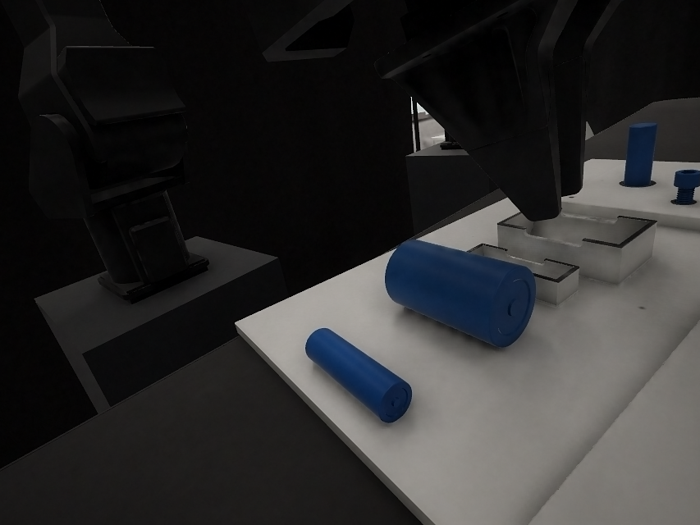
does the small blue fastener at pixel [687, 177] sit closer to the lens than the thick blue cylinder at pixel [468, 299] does No
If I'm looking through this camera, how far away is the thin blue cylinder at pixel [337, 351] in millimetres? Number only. 151
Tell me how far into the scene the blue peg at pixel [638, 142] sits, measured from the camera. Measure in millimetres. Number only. 266
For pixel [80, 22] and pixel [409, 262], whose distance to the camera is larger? pixel [80, 22]
